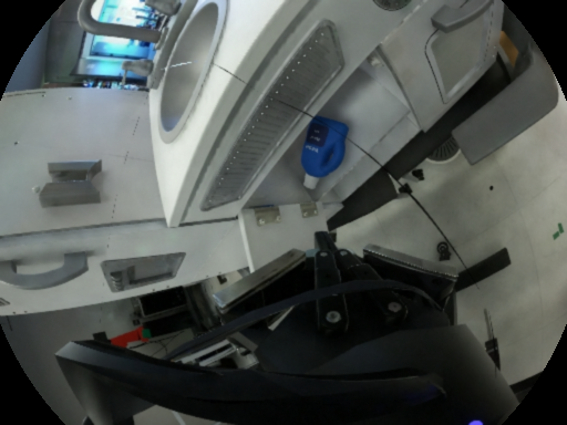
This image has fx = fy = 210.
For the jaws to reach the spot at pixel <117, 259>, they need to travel 22.4 centimeters to the left, 3.5 centimeters down and 1.0 centimeters forward.
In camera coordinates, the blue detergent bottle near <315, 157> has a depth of 33.8 centimeters.
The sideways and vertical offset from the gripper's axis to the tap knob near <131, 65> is 24.3 centimeters to the left and 21.5 centimeters up.
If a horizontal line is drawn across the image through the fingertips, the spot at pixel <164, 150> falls above it.
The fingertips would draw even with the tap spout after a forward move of 5.9 centimeters.
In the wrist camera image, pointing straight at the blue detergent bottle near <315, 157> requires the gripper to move up.
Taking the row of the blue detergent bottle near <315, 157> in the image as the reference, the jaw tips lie below it.
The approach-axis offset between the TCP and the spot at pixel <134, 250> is 1.8 centimeters.
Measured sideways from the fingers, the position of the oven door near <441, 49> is 15.7 centimeters to the right.
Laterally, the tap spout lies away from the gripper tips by 22.2 centimeters to the left.
